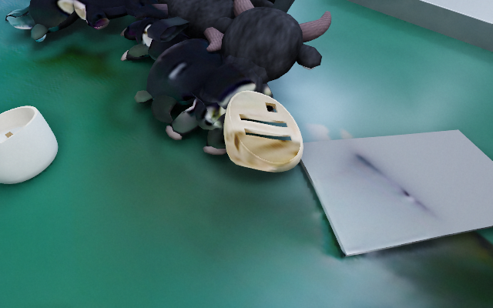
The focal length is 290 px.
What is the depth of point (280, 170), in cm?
20.8
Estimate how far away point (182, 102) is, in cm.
23.2
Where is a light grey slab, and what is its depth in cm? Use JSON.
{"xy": [369, 211], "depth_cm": 19.6}
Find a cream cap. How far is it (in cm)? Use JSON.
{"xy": [249, 155], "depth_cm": 18.8}
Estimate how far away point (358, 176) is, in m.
0.212
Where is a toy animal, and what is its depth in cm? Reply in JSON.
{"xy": [178, 57], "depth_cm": 23.2}
